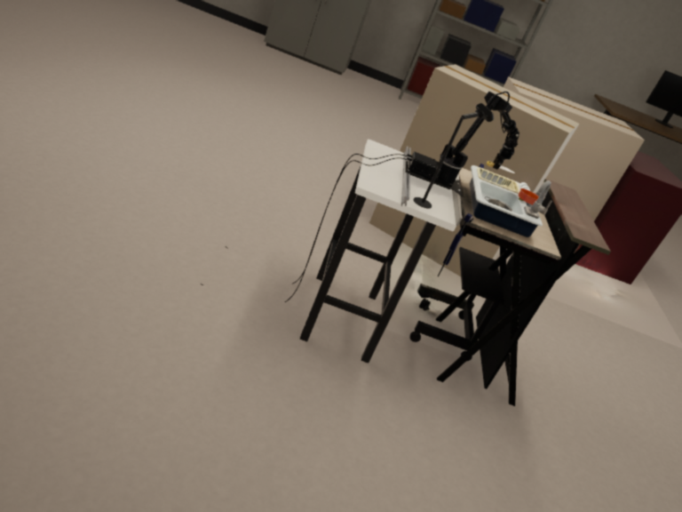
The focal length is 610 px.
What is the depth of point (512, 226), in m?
2.319
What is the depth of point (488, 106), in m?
2.363
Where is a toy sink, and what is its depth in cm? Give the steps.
Location: (519, 225)
Edge pixels: (470, 195), (546, 210)
Apparent size = sqrt((546 - 470)^2 + (210 - 195)^2) = 77 px
Actual size ≈ 30.2 cm
Depth = focal length * actual size / apparent size = 610 * 30.2 / 77 = 239.2 cm
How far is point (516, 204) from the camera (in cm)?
244.7
